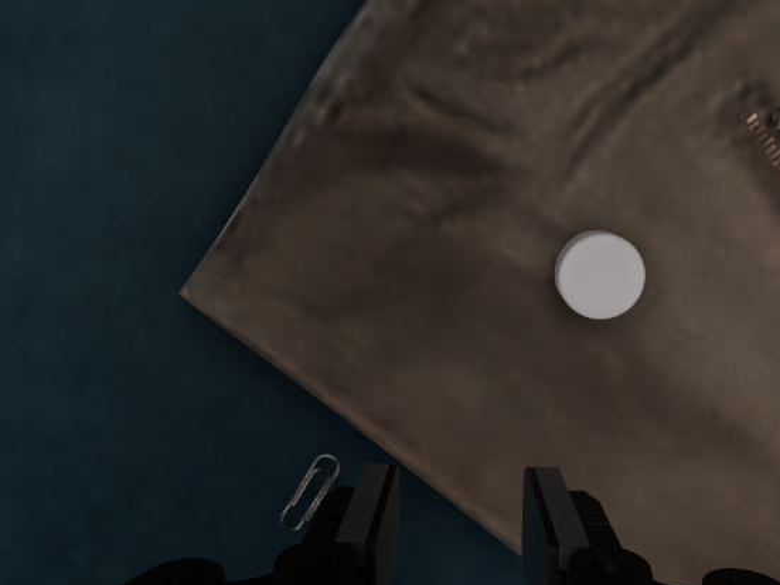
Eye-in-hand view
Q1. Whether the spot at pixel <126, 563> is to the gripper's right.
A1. no

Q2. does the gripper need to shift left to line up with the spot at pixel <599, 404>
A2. no

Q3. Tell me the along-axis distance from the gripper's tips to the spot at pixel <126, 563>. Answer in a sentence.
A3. Along the gripper's pointing direction, the spot at pixel <126, 563> lies ahead of the fingertips by 3.1 inches.

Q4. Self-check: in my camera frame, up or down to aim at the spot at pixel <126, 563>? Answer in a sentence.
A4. To point right at the spot at pixel <126, 563>, the image-frame shift for the gripper is down.

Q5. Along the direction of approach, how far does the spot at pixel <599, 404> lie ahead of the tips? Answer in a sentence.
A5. The gripper's remaining advance to be level with the spot at pixel <599, 404> is 2.0 inches.

